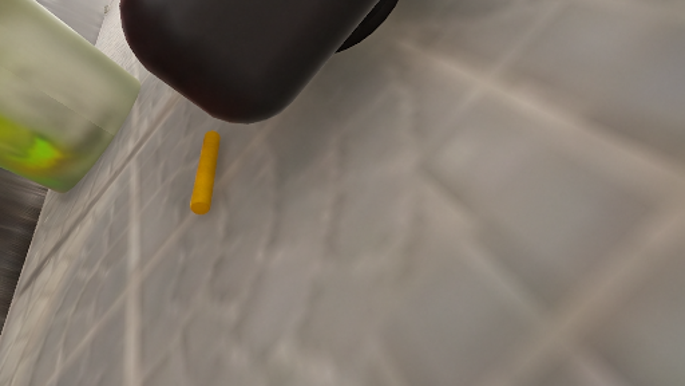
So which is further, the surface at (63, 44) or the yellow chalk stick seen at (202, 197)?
the surface at (63, 44)
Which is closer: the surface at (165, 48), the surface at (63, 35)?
the surface at (165, 48)
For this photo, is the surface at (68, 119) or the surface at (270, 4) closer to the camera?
the surface at (270, 4)
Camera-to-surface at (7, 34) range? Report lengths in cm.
49.7 centimetres
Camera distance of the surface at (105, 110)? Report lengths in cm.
56.2 centimetres
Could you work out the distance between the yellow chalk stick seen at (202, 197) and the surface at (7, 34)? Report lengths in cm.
37.3 centimetres
